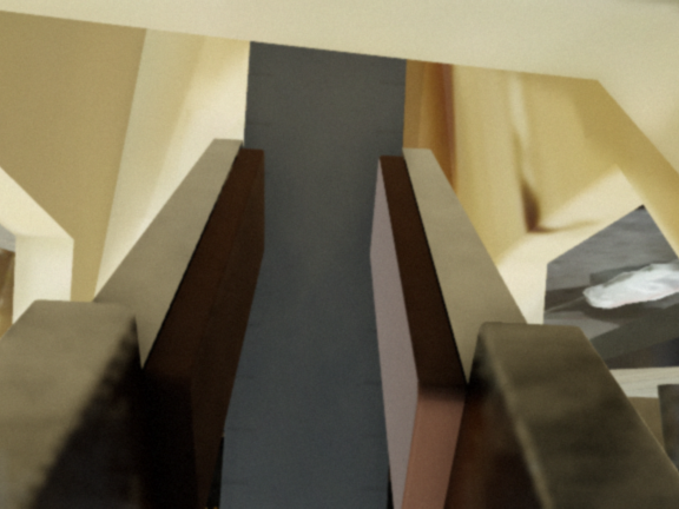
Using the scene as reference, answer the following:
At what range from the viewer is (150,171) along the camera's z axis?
5.01 inches

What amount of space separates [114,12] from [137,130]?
0.092m

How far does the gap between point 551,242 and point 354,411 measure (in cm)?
5.0

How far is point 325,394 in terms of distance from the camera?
0.395 ft

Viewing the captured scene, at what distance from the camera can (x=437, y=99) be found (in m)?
0.134

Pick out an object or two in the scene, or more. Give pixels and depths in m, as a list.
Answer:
- crumpled white plastic bag (670, 275): 0.613 m

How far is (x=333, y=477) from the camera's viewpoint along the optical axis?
4.70 inches

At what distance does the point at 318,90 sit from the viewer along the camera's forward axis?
0.125 metres

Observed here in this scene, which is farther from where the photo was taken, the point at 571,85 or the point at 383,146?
the point at 383,146

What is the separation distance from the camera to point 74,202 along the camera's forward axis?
103mm

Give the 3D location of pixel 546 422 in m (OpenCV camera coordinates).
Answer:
(0.010, 0.008, 0.030)

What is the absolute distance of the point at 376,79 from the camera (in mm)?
126

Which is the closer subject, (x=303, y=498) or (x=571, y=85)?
(x=571, y=85)

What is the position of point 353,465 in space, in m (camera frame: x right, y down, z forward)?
(0.003, 0.041, 0.120)

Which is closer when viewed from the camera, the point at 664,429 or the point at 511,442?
the point at 511,442

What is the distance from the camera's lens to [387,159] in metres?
0.079

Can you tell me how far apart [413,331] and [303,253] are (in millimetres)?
78

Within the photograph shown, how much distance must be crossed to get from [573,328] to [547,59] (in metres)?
0.020
